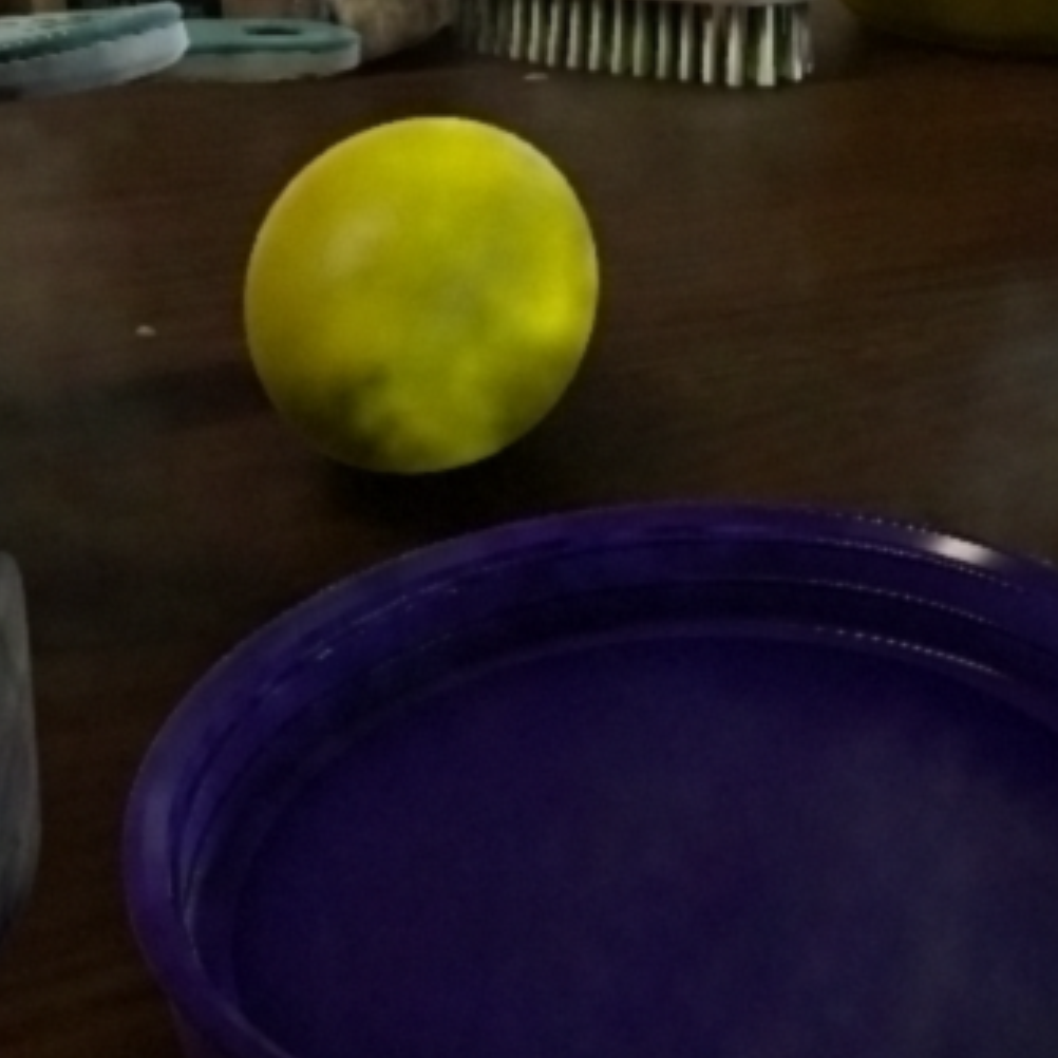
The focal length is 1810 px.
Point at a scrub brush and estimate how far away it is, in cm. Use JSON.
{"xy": [584, 7], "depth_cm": 46.2}
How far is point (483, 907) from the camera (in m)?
0.154
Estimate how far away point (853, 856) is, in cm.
16.0
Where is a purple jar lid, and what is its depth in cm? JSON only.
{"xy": [844, 872], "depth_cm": 15.8}
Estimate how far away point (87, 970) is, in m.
0.151
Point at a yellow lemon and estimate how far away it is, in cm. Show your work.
Position in the image: (397, 324)
Edges: (421, 117), (421, 471)
Apparent size = 471 − 117 = 354 px
True size ≈ 4.5 cm
Depth = focal length × true size ÷ apparent size = 1810 × 4.5 ÷ 354 = 23.0 cm
